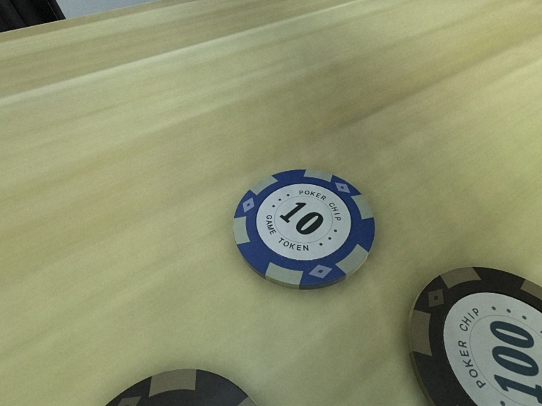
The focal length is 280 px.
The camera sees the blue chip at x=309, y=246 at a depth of 0.074 meters.
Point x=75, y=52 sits 0.173 meters from the camera.
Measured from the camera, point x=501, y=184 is 0.087 meters away.
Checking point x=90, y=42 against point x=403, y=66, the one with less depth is point x=403, y=66.
